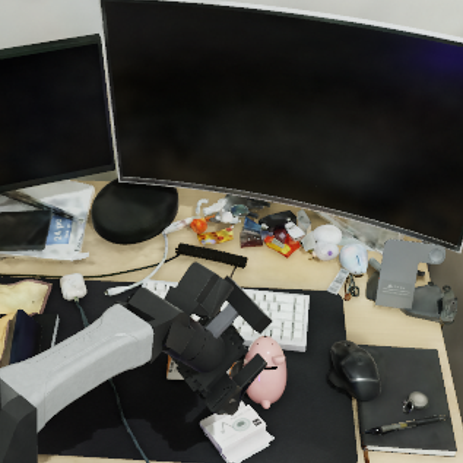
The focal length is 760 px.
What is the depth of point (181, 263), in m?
1.56
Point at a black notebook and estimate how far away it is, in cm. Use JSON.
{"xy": [390, 361], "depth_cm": 133.9}
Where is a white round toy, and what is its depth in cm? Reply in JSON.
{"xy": [333, 235], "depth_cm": 153.8}
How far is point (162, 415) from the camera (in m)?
1.28
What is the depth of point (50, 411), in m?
0.80
